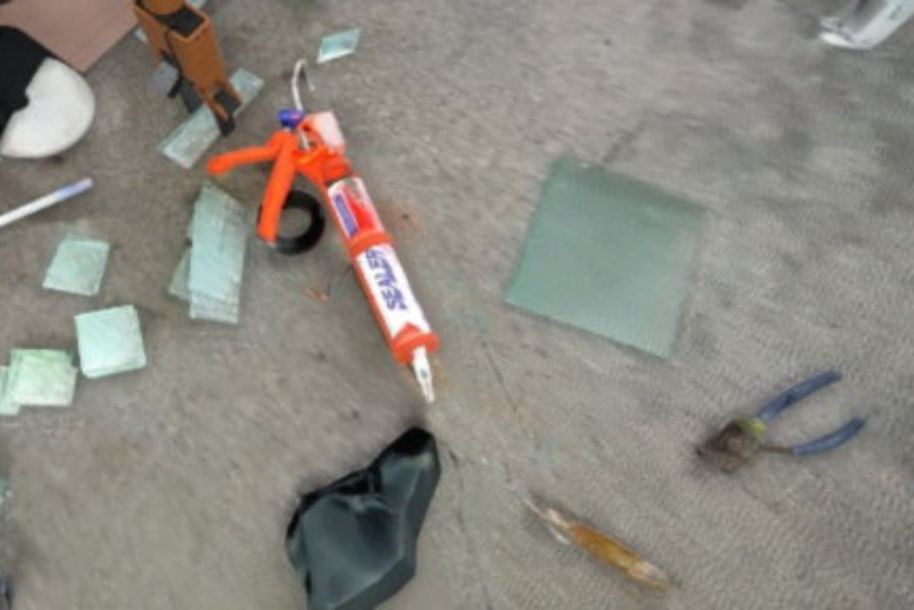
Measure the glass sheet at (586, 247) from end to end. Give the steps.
True size ≈ 19.9 cm
Edges: (531, 228), (687, 283)
Apparent size = √((687 - 531)² + (283 - 228)²) = 165 px
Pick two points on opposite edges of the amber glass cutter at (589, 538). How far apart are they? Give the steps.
True size ≈ 17.1 cm
Edges: (525, 498), (668, 588)
Apparent size = √((668 - 525)² + (588 - 498)²) = 169 px
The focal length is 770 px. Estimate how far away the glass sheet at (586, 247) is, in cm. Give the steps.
Distance from the camera = focal length · true size / apparent size = 770 · 19.9 / 165 = 92.9 cm
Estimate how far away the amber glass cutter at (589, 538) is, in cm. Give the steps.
Distance from the camera = focal length · true size / apparent size = 770 · 17.1 / 169 = 77.9 cm
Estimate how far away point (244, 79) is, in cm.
101.3
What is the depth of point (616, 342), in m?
0.911
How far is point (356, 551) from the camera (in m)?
0.784
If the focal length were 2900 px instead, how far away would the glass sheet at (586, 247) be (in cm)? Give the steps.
Distance from the camera = focal length · true size / apparent size = 2900 · 19.9 / 165 = 349.8 cm
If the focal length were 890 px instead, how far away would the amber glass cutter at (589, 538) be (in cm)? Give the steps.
Distance from the camera = focal length · true size / apparent size = 890 · 17.1 / 169 = 90.1 cm
